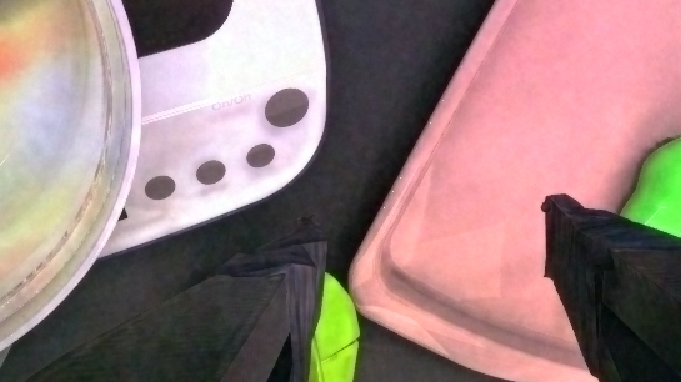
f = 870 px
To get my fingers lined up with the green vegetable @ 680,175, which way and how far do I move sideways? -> 102 mm to the right
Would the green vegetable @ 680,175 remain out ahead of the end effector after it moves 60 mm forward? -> yes
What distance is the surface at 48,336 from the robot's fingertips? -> 172 mm
